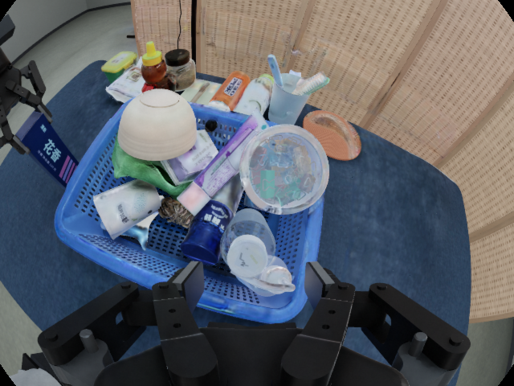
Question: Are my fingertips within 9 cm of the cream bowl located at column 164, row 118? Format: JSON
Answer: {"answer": false}

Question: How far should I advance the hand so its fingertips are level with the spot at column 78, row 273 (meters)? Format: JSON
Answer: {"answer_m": 0.120}

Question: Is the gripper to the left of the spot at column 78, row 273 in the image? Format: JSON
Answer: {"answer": false}

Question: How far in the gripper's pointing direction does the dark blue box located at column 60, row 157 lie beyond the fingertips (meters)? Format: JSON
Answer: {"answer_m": 0.115}

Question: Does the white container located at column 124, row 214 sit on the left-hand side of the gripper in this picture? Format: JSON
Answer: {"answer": true}

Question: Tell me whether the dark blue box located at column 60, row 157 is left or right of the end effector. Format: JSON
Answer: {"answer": "left"}

